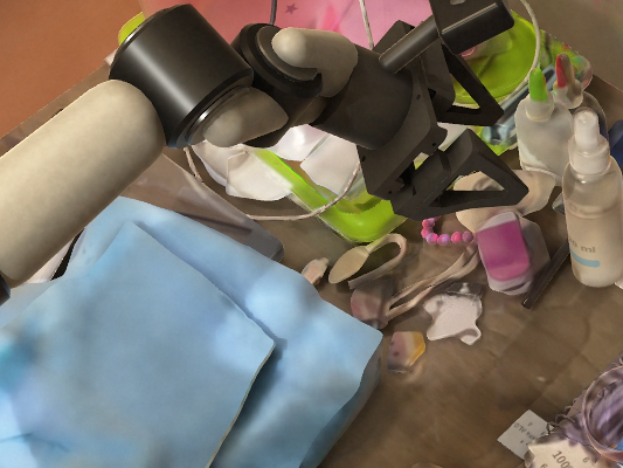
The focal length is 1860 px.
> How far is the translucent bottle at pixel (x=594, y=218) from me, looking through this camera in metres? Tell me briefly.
Around 1.2 metres.
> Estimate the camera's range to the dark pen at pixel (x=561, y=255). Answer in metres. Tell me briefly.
Close to 1.3 metres.
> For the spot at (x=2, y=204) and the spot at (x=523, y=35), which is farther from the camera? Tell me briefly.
the spot at (x=523, y=35)
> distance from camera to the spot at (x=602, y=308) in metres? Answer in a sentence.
It's about 1.3 metres away.
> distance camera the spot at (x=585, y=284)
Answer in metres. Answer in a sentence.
It's roughly 1.3 metres from the lens.
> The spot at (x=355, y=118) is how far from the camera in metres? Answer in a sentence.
The camera is 1.1 metres from the spot at (x=355, y=118).
